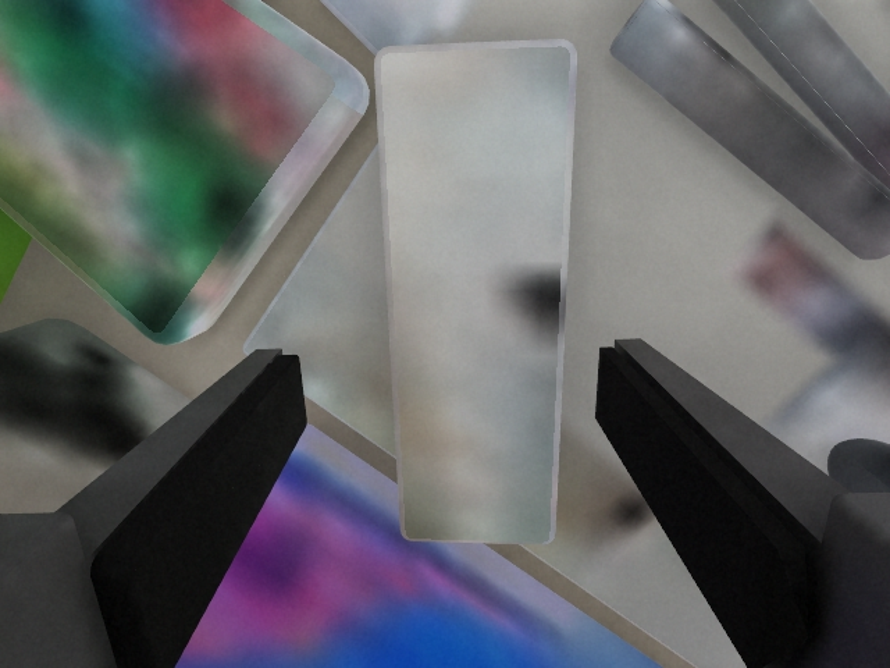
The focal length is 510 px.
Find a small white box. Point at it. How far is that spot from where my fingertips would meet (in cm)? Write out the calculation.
Where the fingertips would meet: at (448, 385), depth ≈ 8.1 cm
Small white box: at (451, 297), depth ≈ 10.2 cm
Ahead = object depth − fingertip depth = 10.2 − 8.1 = 2.1 cm
Right of the fingertips ≈ 0.1 cm
Down from the fingertips ≈ -1.6 cm
Distance = √(ahead² + right² + down²) = √(2.1² + 0.1² + (-1.6)²) = 2.6 cm
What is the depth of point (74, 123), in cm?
9.9
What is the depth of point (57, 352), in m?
0.12
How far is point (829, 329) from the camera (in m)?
0.11
